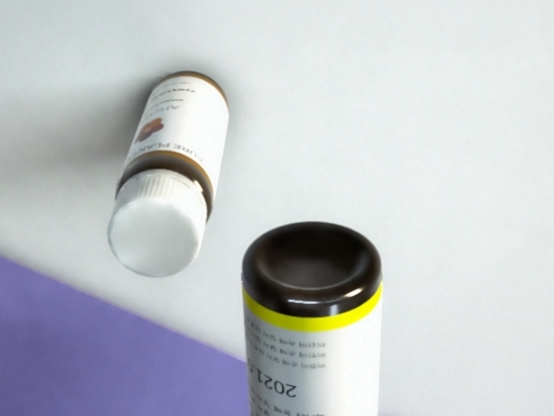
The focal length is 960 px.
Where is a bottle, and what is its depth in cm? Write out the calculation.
Pixel: (332, 392)
Opposite edges: (248, 385), (378, 385)
Apparent size = 378 - 248 = 130 px
Physical size ≈ 2.3 cm
Distance = focal length · physical size / apparent size = 960 · 2.3 / 130 = 17.0 cm
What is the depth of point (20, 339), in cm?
32.4
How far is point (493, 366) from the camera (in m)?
0.33
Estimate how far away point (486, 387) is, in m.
0.33
